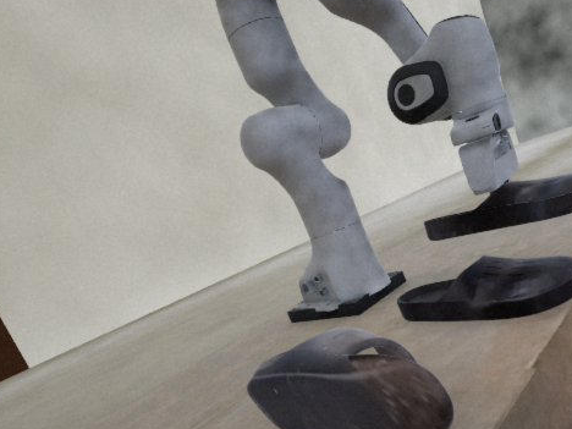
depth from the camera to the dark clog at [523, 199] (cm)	61.1
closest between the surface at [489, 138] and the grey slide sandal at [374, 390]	grey slide sandal at [374, 390]
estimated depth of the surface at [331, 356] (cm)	37.7
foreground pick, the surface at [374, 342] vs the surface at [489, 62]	surface at [374, 342]
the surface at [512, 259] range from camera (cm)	60.0
